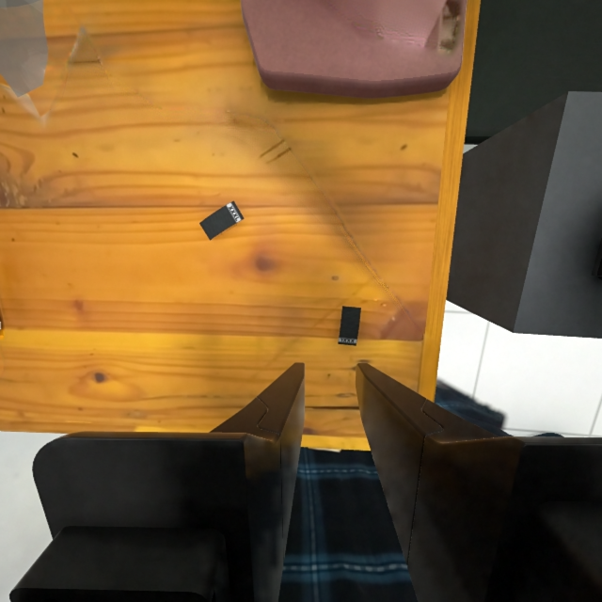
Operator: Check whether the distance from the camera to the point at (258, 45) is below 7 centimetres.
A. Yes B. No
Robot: B
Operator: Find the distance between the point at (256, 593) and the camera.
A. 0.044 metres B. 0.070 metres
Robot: A
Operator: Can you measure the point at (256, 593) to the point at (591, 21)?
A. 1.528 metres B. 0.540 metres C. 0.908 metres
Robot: B
